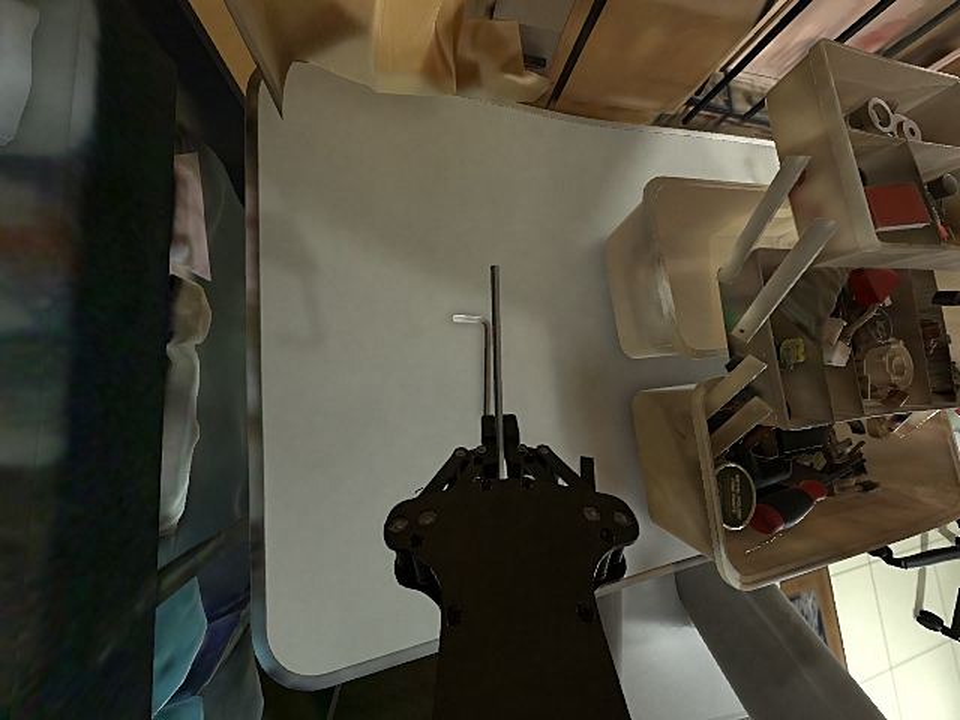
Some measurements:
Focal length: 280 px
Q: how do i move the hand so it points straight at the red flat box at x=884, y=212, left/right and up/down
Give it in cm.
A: 24 centimeters right, 11 centimeters up
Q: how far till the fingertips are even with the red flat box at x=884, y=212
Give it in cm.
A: ~6 centimeters
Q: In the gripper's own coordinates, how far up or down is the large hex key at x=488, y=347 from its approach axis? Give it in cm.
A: 1 centimeter down
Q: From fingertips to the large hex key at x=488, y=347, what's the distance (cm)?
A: ~14 centimeters
